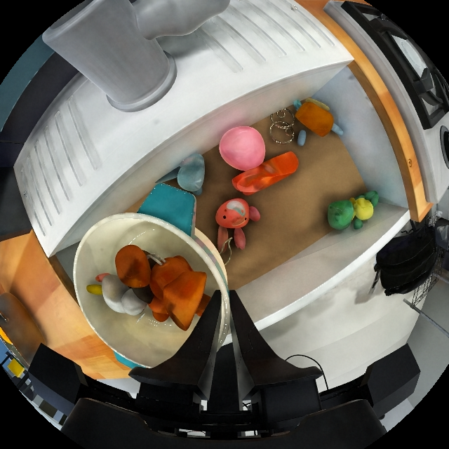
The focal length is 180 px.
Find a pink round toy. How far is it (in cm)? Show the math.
Location: (246, 155)
Edge pixels: (219, 148), (265, 148)
Size in pixels = 265 - 219 = 46 px
Real size ~ 4.1 cm
Distance = focal length * real size / size in pixels = 180 * 4.1 / 46 = 16.0 cm
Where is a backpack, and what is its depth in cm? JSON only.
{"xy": [398, 255], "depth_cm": 60.5}
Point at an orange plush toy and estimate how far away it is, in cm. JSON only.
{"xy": [177, 278], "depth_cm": 10.3}
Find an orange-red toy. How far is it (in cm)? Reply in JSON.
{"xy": [280, 167], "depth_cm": 16.8}
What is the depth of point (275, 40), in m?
0.077
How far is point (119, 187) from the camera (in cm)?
12.0
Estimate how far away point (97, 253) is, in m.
0.126
